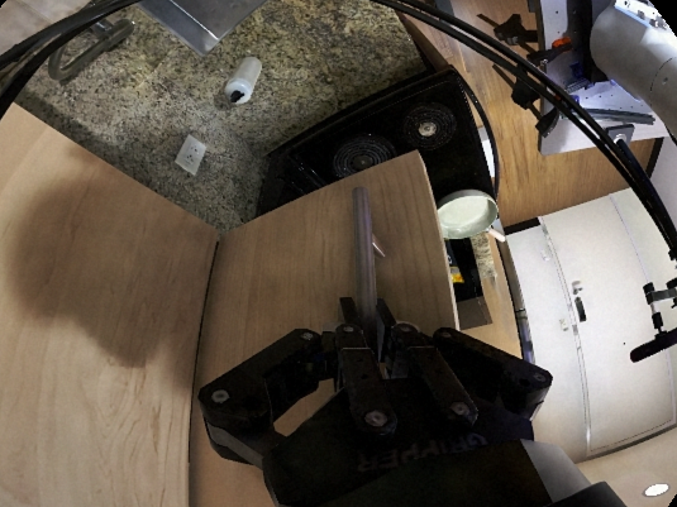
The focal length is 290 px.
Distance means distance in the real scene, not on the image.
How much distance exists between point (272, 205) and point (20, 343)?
70.3cm

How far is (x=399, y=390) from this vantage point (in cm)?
8.7

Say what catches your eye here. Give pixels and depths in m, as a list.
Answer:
- frying pan (453, 213): 1.108 m
- freezer door (527, 333): 1.557 m
- soap dispenser (241, 81): 0.535 m

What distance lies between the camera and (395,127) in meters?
0.79

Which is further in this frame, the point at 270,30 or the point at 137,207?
the point at 270,30

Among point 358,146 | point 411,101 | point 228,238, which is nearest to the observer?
point 228,238

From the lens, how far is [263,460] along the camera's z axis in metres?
0.06

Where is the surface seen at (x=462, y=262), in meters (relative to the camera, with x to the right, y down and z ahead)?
(0.608, 0.039, 1.321)

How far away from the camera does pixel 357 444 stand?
0.205ft

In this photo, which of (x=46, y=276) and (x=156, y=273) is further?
(x=156, y=273)

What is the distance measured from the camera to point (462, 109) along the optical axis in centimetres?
70.7

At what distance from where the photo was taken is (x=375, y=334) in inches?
5.69

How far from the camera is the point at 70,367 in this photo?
0.464 feet

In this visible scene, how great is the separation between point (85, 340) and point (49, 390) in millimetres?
54

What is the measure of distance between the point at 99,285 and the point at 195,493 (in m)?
0.22

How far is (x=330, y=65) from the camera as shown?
66.5 centimetres

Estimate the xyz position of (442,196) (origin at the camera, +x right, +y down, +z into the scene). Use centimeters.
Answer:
(40.0, -22.1, 104.7)

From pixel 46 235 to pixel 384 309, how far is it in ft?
0.89
